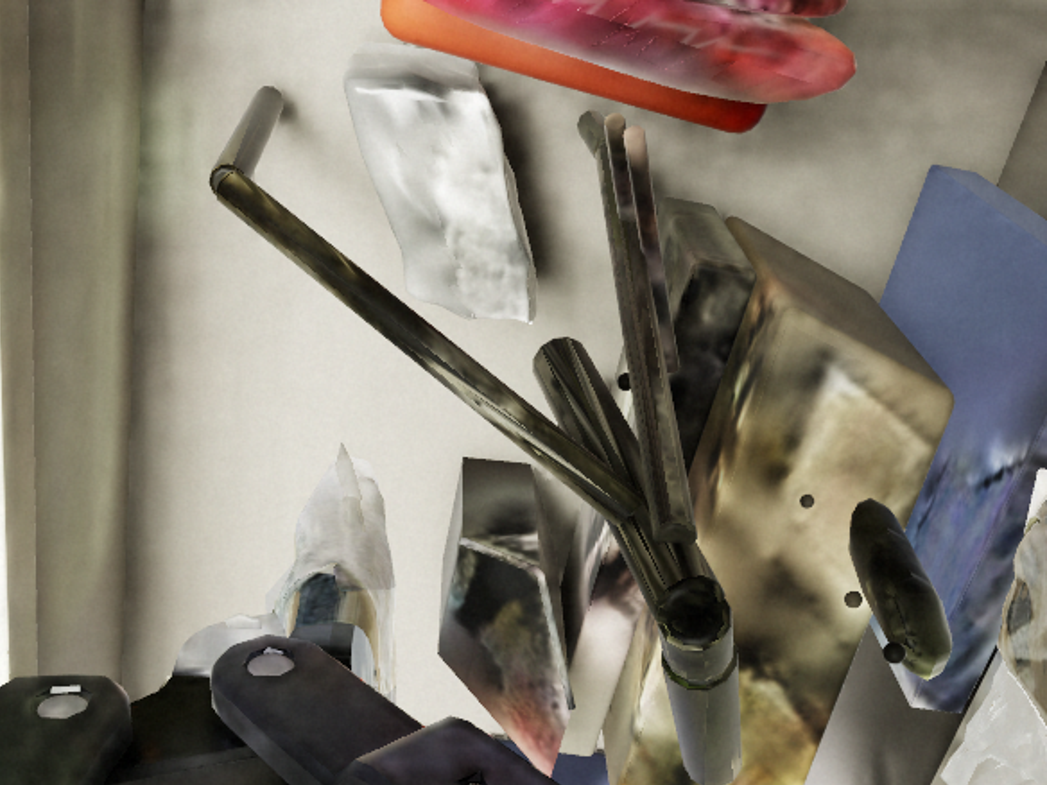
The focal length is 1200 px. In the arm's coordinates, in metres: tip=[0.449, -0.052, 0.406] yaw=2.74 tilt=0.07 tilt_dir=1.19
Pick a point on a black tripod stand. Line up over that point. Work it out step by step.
Black tripod stand: at (594, 420)
Spot straight below the gripper: (556, 105)
Offset right in the image ≈ 0.003 m
Offset up in the image ≈ -0.051 m
Image right, in the arm's axes = (cos(yaw), sin(yaw)) = (cos(2.74), sin(2.74)) = (-0.920, 0.391)
Image up, in the arm's axes = (-sin(yaw), cos(yaw)) = (-0.391, -0.920)
Move = offset right × image right + offset up × image up = 0.003 × (-0.920, 0.391) + (-0.051) × (-0.391, -0.920) = (0.017, 0.048) m
New position = tip + move = (0.449, -0.052) + (0.017, 0.048) = (0.466, -0.004) m
Length of the move = √(0.017² + 0.048²) = 0.051 m
Lined up to begin with (within 0.02 m)? 0.051 ≥ 0.02, so no
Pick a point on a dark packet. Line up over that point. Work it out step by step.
Dark packet: at (492, 577)
Spot straight below the gripper: (556, 105)
Offset right in the image ≈ -0.023 m
Offset up in the image ≈ -0.154 m
Image right, in the arm's axes = (cos(yaw), sin(yaw)) = (cos(2.74), sin(2.74)) = (-0.920, 0.391)
Image up, in the arm's axes = (-sin(yaw), cos(yaw)) = (-0.391, -0.920)
Move = offset right × image right + offset up × image up = -0.023 × (-0.920, 0.391) + (-0.154) × (-0.391, -0.920) = (0.081, 0.133) m
New position = tip + move = (0.449, -0.052) + (0.081, 0.133) = (0.530, 0.081) m
Length of the move = √(0.081² + 0.133²) = 0.156 m
Lined up to begin with (within 0.02 m)? 0.156 ≥ 0.02, so no
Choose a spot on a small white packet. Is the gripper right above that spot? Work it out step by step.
Small white packet: at (432, 151)
Spot straight below the gripper: (556, 105)
Offset right in the image ≈ -0.043 m
Offset up in the image ≈ 0.000 m
Image right, in the arm's axes = (cos(yaw), sin(yaw)) = (cos(2.74), sin(2.74)) = (-0.920, 0.391)
Image up, in the arm's axes = (-sin(yaw), cos(yaw)) = (-0.391, -0.920)
Move = offset right × image right + offset up × image up = -0.043 × (-0.920, 0.391) + 0.000 × (-0.391, -0.920) = (0.040, -0.017) m
New position = tip + move = (0.449, -0.052) + (0.040, -0.017) = (0.489, -0.069) m
Length of the move = √(0.040² + (-0.017)²) = 0.043 m
Lined up (within 0.02 m)? 0.043 ≥ 0.02, so no
